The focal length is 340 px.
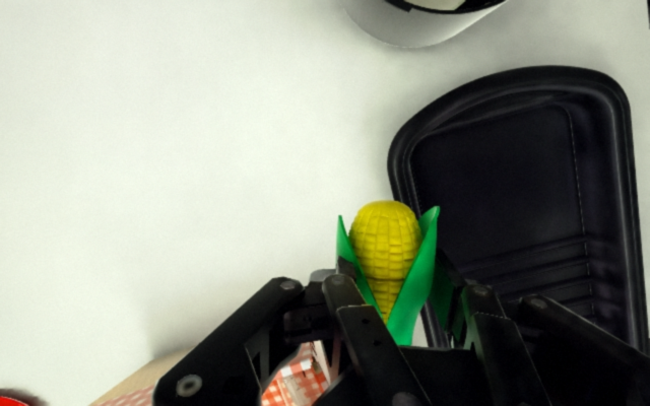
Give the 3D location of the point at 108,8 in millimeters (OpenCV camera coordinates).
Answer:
(-144, -129, 224)

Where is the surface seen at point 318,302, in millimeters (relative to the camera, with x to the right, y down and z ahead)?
(-2, 35, 119)

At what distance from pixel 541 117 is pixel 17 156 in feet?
1.227

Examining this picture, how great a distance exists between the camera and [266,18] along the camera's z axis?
0.224 meters

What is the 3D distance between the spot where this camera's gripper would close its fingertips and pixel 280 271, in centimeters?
11.4

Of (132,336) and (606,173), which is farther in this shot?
(132,336)

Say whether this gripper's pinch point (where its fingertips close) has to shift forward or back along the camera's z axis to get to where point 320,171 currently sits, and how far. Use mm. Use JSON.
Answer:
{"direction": "forward", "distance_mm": 74}

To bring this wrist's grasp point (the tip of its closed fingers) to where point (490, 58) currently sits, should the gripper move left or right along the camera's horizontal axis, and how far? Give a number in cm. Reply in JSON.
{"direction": "right", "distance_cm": 8.1}

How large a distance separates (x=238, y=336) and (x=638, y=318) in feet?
0.934

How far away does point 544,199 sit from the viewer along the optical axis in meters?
0.246

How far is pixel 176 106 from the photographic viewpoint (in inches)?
9.30

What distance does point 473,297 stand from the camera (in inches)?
4.63

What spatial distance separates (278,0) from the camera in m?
0.222

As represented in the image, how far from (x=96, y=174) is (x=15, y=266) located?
0.337 ft

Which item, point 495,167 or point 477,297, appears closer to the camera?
point 477,297

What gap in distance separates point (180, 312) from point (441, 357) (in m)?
0.233

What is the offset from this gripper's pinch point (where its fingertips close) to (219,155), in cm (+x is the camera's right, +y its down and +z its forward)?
(-10.7, -6.3, 7.2)

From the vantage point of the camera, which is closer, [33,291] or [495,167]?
[495,167]

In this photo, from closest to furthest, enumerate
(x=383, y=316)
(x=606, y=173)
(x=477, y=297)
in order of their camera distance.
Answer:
(x=477, y=297) → (x=383, y=316) → (x=606, y=173)

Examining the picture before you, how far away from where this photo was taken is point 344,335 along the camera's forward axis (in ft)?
0.307

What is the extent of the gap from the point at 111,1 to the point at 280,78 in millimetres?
121

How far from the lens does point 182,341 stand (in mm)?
274

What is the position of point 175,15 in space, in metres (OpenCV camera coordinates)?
(-0.100, -0.125, 0.224)

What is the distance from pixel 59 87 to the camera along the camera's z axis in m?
0.234

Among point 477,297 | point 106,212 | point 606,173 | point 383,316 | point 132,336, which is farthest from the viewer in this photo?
point 132,336

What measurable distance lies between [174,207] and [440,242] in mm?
201

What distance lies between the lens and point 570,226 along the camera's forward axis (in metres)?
0.250
